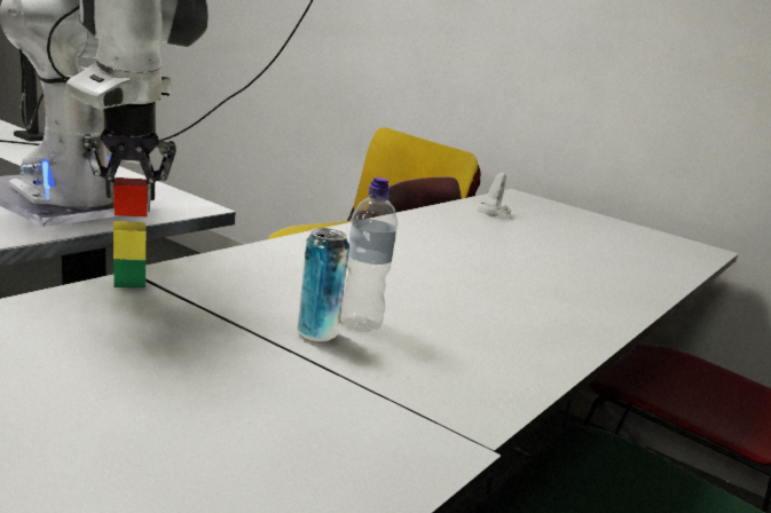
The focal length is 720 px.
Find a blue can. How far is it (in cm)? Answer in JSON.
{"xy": [329, 281], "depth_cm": 106.6}
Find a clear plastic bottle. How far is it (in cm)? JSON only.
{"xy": [366, 296], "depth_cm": 114.0}
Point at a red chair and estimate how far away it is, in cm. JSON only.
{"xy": [701, 404], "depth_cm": 182.3}
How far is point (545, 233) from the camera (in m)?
1.947
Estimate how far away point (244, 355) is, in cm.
103.4
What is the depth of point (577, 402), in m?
2.560
